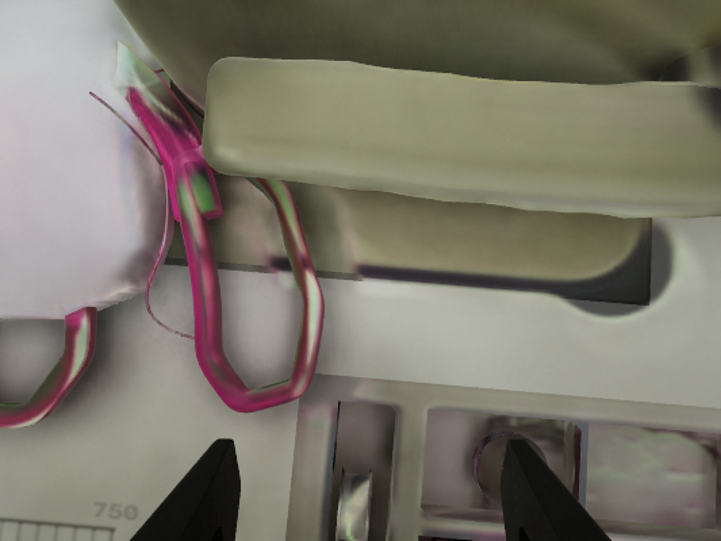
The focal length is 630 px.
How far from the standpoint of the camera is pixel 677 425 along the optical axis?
0.566 ft

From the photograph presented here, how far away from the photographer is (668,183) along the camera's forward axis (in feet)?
0.343

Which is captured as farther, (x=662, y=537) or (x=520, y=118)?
(x=662, y=537)

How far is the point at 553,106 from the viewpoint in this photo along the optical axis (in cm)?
11.0

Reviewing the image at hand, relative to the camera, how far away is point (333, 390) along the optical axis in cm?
17.5

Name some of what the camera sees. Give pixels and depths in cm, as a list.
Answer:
- pink handled scissors (164, 123): 16.9 cm

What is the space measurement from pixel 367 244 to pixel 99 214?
72 mm

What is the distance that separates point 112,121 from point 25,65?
2.7 cm

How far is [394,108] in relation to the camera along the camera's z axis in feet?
0.361

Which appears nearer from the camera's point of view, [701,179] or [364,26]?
[701,179]

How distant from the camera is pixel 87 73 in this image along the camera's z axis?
17.1cm

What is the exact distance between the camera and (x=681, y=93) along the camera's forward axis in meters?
0.107

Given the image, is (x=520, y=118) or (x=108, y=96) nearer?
(x=520, y=118)

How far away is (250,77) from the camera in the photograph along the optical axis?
11.0 centimetres

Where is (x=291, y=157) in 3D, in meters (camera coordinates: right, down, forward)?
(-0.012, -0.019, 0.106)

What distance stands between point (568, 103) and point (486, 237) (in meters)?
0.073

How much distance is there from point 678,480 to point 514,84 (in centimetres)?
13.8

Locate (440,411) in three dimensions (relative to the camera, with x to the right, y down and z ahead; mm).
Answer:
(24, 43, 189)
